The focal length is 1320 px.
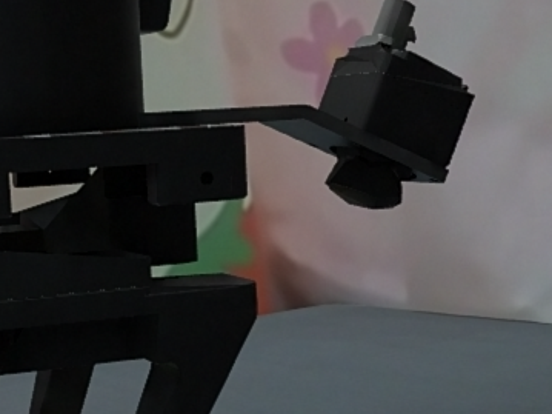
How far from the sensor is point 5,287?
0.729 ft

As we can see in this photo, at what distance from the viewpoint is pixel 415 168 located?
0.300 meters

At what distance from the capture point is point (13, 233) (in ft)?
0.992

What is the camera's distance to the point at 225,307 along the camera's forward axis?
9.44 inches

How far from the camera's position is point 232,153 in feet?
0.781

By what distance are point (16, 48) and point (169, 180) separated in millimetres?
40

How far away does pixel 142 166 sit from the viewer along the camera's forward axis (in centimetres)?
26.5

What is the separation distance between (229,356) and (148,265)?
25 mm

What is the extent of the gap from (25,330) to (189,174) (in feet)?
0.131

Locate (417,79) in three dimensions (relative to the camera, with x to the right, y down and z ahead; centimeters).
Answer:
(3.1, -2.8, 29.9)

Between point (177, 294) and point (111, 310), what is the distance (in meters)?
0.013

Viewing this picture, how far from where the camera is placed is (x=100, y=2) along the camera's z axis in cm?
25.3

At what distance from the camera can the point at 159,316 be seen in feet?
0.769

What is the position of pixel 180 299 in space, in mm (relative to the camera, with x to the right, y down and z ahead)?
(-17, 16, 236)

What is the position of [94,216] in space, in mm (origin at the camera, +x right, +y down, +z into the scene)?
(-37, 2, 268)

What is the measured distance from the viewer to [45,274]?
0.739 feet

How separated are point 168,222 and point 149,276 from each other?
3.2 centimetres

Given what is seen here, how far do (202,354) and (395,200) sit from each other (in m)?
0.079
